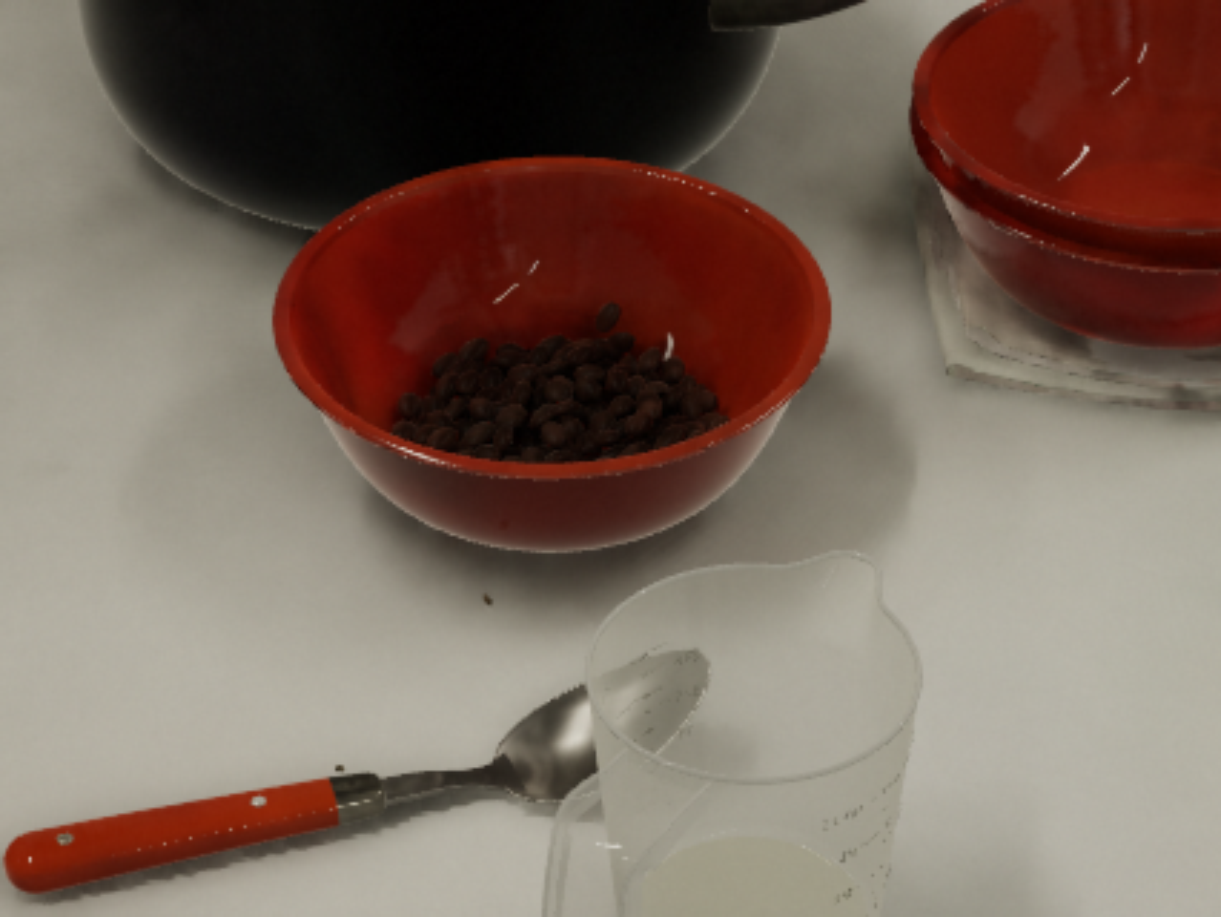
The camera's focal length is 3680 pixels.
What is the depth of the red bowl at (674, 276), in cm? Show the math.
True size ≈ 15.5 cm
Edge pixels: (280, 355), (822, 355)
Size in pixels = 822 − 280 = 542 px
Distance from the camera = focal length × true size ÷ size in pixels = 3680 × 15.5 ÷ 542 = 105.2 cm
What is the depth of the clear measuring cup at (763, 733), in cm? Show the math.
True size ≈ 7.6 cm
Edge pixels: (594, 733), (910, 733)
Size in pixels = 910 − 594 = 316 px
Distance from the camera = focal length × true size ÷ size in pixels = 3680 × 7.6 ÷ 316 = 88.5 cm
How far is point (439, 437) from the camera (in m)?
1.090
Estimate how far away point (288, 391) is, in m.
1.136
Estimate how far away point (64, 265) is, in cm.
119.0
